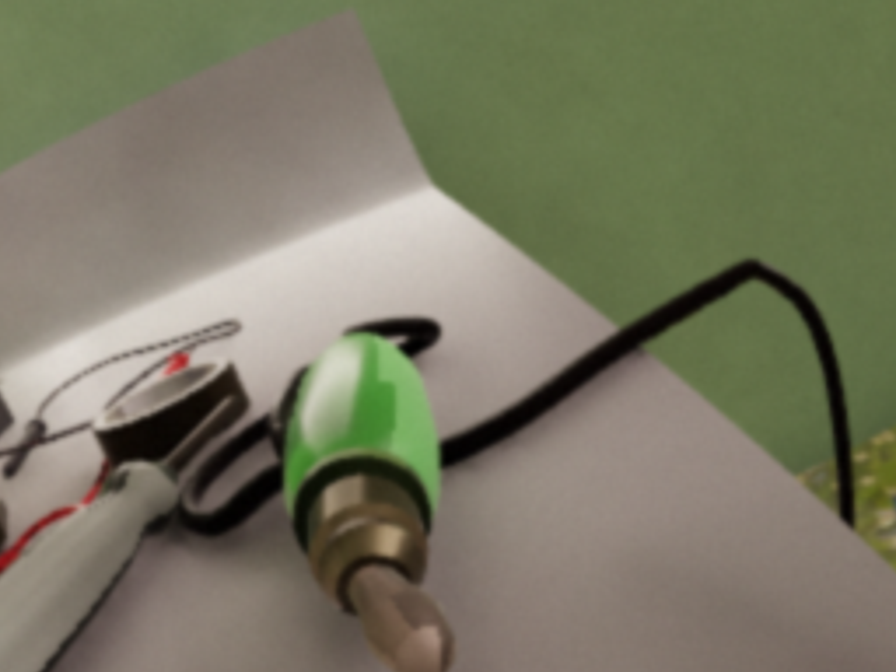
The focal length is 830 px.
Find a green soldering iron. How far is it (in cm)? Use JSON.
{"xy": [348, 453], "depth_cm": 14.5}
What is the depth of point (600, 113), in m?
1.093
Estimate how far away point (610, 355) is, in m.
0.211
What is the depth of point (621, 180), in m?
1.125
